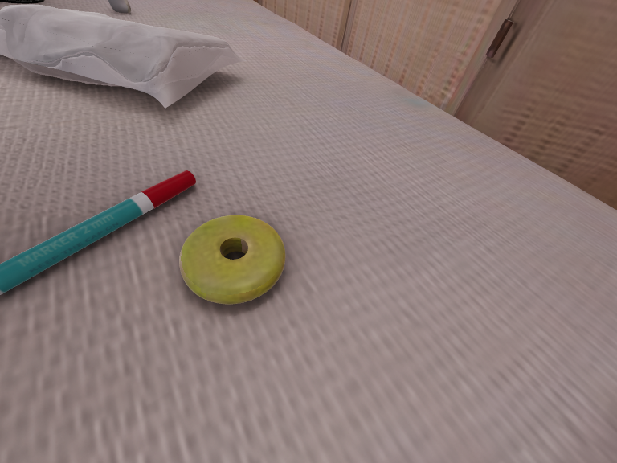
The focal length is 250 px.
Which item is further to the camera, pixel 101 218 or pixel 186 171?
pixel 186 171

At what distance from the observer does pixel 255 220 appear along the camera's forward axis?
0.184 meters

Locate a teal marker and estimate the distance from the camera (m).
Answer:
(21, 272), 0.142 m

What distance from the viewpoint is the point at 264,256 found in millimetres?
165

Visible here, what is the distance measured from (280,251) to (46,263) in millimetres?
138

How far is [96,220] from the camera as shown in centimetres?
16.7

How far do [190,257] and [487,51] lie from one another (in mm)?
492

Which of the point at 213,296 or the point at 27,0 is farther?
the point at 27,0

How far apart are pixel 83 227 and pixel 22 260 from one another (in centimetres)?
3.2

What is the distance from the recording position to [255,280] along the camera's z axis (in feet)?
0.501

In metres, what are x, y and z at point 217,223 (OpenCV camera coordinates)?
(-0.064, -0.006, 0.177)

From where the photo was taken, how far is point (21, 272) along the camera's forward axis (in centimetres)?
14.2

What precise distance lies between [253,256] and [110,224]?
0.101 m

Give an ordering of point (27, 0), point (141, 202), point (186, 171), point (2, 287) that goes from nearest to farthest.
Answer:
point (2, 287)
point (141, 202)
point (186, 171)
point (27, 0)

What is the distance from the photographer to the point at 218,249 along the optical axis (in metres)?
0.163

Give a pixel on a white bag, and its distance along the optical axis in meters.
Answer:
(116, 66), 0.274 meters

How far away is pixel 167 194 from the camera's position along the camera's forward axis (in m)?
0.198

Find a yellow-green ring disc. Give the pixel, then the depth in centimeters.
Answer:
[263,252], 16.7 centimeters

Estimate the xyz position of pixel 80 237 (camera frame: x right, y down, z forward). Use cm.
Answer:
(-14.5, 0.4, 16.0)

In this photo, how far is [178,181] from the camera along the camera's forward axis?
8.01 inches
